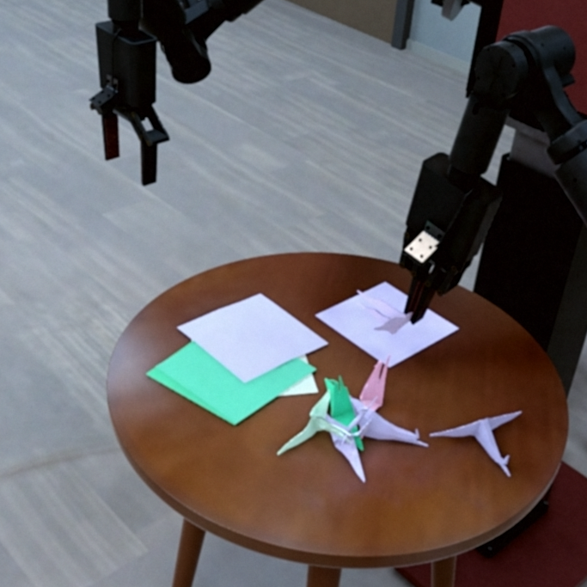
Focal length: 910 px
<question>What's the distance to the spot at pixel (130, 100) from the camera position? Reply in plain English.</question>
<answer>From the lens, the spot at pixel (130, 100) is about 1.27 m away.</answer>
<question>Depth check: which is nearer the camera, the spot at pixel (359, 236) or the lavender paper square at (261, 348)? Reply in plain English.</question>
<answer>Of the spot at pixel (359, 236) and the lavender paper square at (261, 348), the one in front from the camera's view is the lavender paper square at (261, 348).</answer>
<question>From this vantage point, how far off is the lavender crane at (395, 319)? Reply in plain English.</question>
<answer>In camera coordinates, the lavender crane at (395, 319) has a depth of 1.15 m.</answer>
